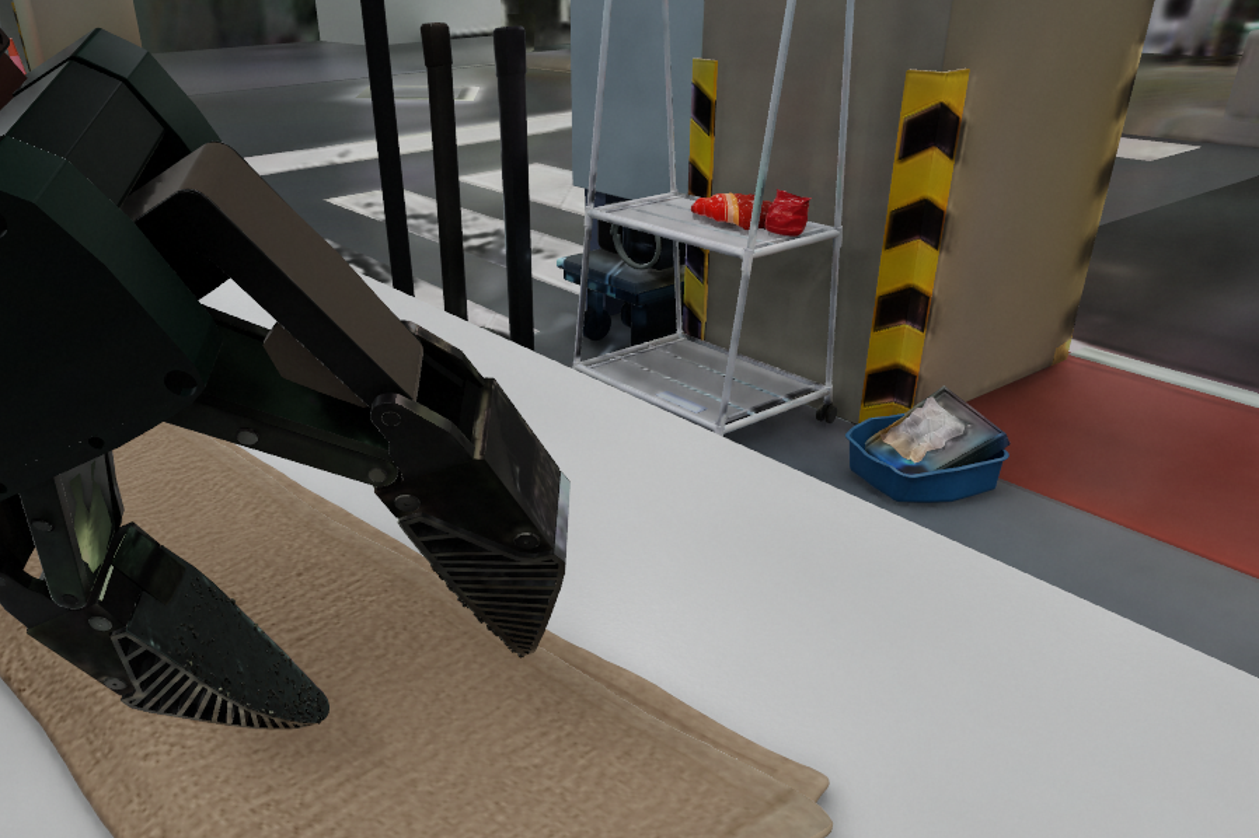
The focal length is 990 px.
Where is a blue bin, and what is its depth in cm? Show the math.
Position in the image: (902, 472)
Edge pixels: (867, 482), (996, 426)
Apparent size = sqrt((996 - 867)^2 + (482 - 426)^2) = 141 px
Real size ≈ 28.8 cm
Depth = focal length * real size / apparent size = 990 * 28.8 / 141 = 202.2 cm
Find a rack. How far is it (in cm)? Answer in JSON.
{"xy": [731, 373], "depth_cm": 215.3}
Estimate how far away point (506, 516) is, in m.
0.204
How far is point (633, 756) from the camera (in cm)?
33.2
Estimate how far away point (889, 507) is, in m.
2.067
